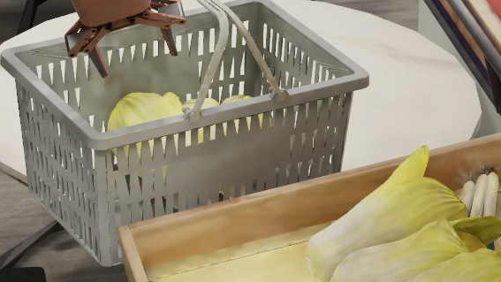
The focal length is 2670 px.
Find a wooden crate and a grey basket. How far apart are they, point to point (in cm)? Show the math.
Wooden crate: pixel (144, 236), depth ≈ 314.1 cm
Grey basket: pixel (90, 217), depth ≈ 324.0 cm
Gap in the image plane ≈ 6.8 cm
Depth gap = 324.0 − 314.1 = 9.9 cm
Distance = √(gap in the image plane² + depth gap²) = √(6.8² + 9.9²) = 12.0 cm
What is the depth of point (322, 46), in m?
3.366
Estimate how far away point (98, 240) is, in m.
3.234
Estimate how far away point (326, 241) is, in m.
3.015
